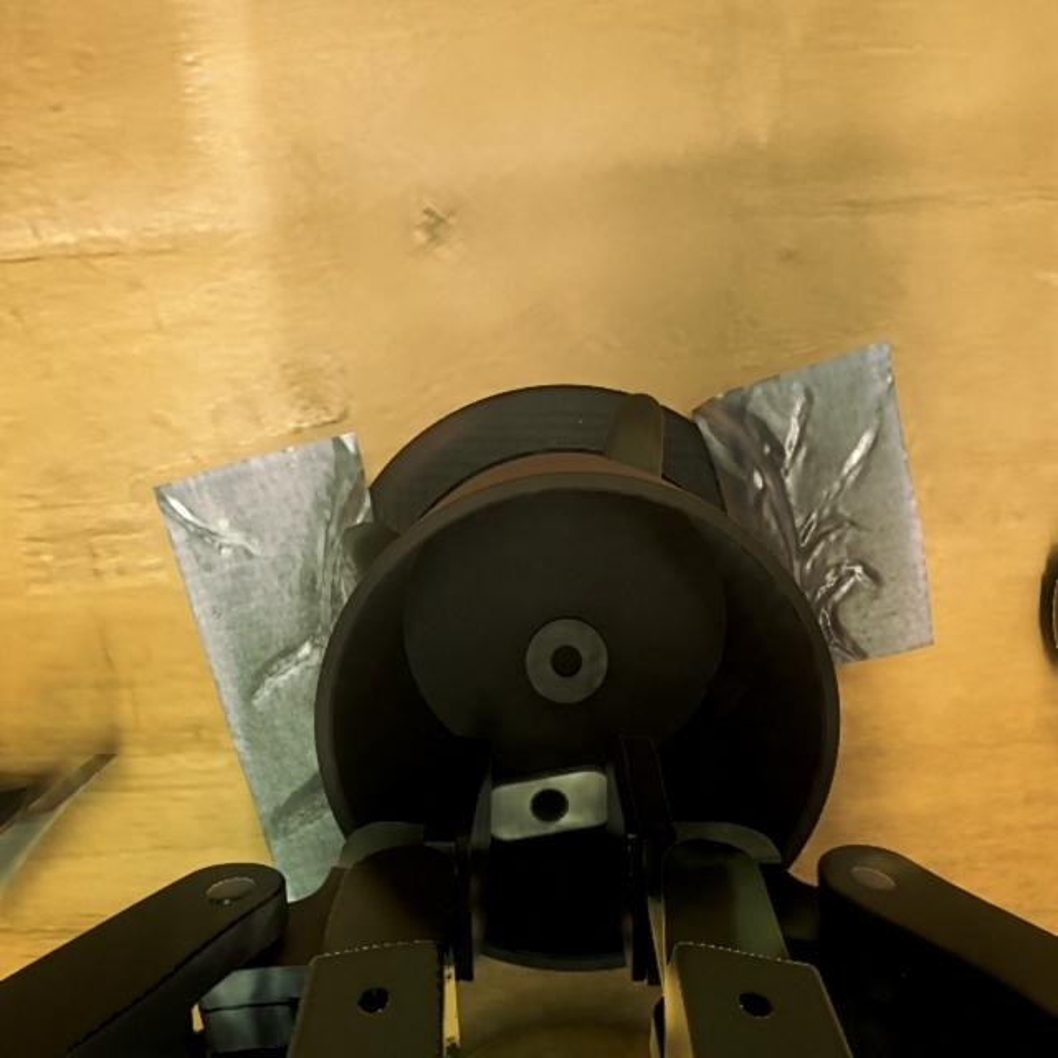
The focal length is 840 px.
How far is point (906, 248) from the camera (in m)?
0.18
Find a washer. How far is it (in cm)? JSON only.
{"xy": [541, 653], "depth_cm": 18.7}
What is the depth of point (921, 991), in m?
0.09
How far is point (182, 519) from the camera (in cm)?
18.9
